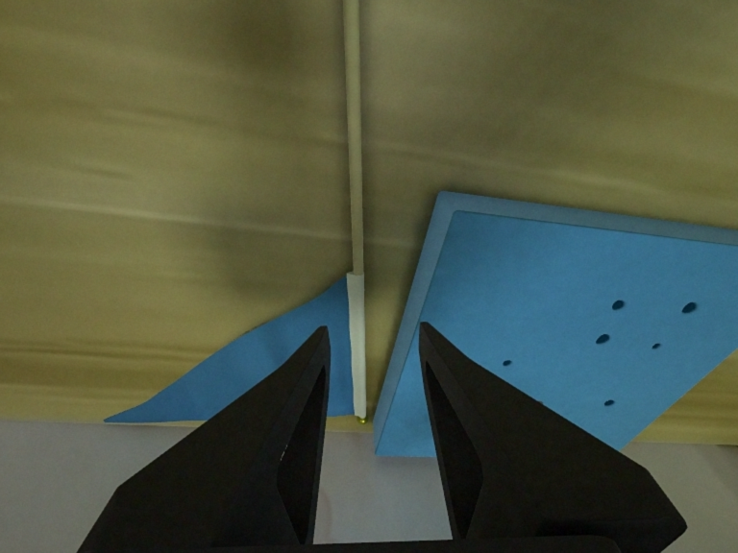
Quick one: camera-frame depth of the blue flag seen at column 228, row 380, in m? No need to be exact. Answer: 0.21 m.
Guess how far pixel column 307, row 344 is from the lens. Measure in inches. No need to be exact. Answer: 4 in.
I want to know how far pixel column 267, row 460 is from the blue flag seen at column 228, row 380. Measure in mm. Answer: 181 mm.
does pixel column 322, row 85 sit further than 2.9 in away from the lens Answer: Yes.
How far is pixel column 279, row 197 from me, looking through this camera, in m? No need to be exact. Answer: 0.14 m.
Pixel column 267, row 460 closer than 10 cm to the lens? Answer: Yes.
